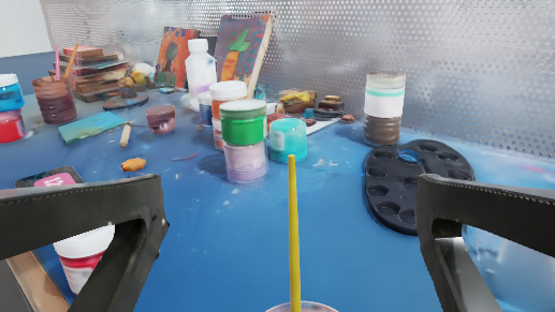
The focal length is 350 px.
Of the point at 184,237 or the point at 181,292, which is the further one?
the point at 184,237

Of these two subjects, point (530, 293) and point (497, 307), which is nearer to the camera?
point (497, 307)

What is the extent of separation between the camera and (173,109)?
2.248 ft

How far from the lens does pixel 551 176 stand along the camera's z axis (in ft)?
1.52

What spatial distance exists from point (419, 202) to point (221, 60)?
2.842 feet

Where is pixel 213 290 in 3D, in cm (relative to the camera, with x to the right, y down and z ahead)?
(-5.8, 12.1, 32.4)

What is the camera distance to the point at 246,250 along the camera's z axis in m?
0.37

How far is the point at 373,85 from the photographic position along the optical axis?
1.832 ft

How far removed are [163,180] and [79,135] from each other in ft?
0.89

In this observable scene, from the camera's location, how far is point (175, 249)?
0.38 meters

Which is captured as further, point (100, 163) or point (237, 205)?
point (100, 163)

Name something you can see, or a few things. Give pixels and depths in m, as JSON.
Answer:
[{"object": "pale pink paint jar", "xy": [249, 156], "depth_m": 0.486}, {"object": "teal paint jar", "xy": [290, 129], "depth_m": 0.532}, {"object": "stacked board", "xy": [113, 67], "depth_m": 1.023}, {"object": "teal painted board", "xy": [85, 132], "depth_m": 0.697}, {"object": "yellow handled paintbrush", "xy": [293, 284], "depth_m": 0.186}]

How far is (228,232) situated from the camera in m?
0.40

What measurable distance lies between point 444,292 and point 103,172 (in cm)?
57.3

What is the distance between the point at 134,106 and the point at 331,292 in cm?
72.4

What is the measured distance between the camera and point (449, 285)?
72 millimetres

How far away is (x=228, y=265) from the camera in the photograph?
35.2 cm

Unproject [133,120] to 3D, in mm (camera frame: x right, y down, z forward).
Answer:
(-315, -79, 787)
